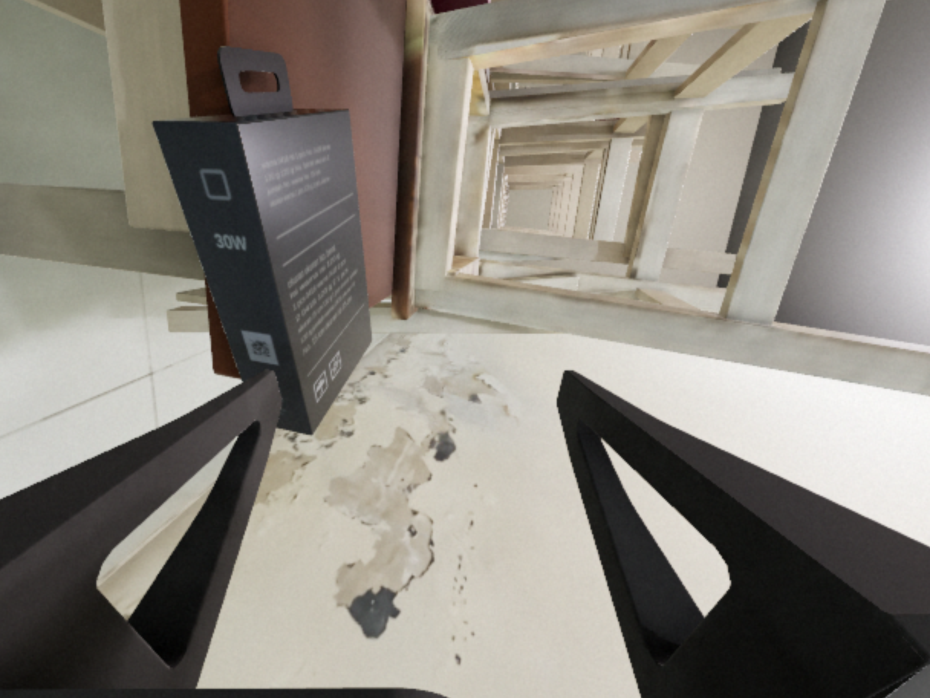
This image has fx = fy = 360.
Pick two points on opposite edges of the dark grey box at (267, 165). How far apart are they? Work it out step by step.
Physical size ≈ 17.7 cm
Edge pixels: (225, 46), (344, 385)
Size in the image = √((344 - 225)² + (385 - 46)²) = 359 px
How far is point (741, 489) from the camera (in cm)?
5.5
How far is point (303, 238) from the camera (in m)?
0.169
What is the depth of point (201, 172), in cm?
13.5
